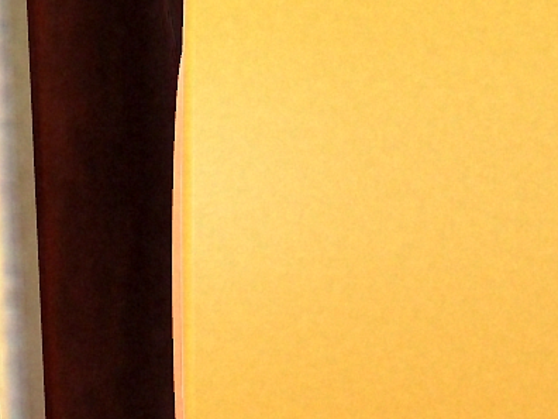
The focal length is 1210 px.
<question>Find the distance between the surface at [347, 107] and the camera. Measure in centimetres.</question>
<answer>11.9 cm</answer>
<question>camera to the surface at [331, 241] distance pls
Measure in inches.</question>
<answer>4.6 in</answer>
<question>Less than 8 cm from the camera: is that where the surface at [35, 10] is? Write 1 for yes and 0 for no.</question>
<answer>0</answer>
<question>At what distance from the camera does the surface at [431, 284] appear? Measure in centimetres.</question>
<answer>11.6 cm</answer>
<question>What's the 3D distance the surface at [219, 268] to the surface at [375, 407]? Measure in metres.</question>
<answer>0.020 m</answer>
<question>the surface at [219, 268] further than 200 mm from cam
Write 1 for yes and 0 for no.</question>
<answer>0</answer>
